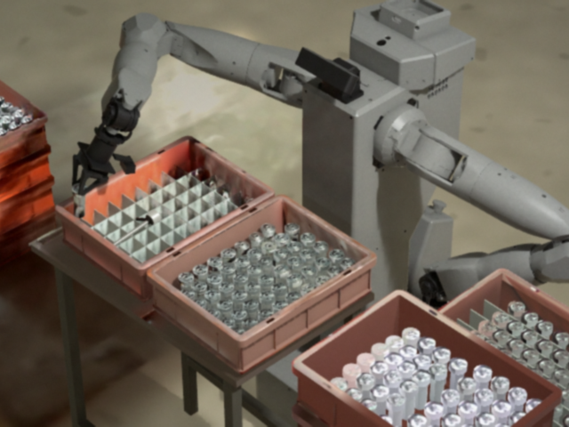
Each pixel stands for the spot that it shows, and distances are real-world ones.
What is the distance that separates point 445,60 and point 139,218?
82.5cm

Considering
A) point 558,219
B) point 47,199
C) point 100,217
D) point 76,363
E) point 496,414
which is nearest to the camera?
point 496,414

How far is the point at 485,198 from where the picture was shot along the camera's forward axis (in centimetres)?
406.6

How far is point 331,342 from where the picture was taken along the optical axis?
3.481 m

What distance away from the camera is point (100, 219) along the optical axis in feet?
14.097

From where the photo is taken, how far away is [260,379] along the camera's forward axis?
15.951ft

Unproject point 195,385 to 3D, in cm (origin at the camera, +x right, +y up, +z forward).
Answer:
(-25.1, -48.4, 497.5)

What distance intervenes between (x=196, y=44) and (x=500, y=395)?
1.411 m

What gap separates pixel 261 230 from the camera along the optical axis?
4202 mm

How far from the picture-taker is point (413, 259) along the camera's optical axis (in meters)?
4.702

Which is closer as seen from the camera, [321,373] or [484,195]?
[321,373]

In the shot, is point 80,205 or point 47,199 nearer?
point 80,205

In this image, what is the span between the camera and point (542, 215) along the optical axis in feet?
13.173

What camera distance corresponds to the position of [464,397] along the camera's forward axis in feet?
11.291

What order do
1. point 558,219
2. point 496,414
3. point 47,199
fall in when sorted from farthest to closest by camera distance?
point 47,199
point 558,219
point 496,414

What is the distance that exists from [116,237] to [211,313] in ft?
1.334

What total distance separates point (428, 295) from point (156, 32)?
36.96 inches

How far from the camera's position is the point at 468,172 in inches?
160.62

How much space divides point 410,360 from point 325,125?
87.2cm

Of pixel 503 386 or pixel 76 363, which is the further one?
pixel 76 363

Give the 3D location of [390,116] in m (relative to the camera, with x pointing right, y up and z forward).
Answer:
(0.251, 0.230, 4.178)

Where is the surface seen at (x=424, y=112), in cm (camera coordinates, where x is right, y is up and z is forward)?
(34.0, 24.5, 429.2)

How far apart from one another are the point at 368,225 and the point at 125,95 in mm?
699
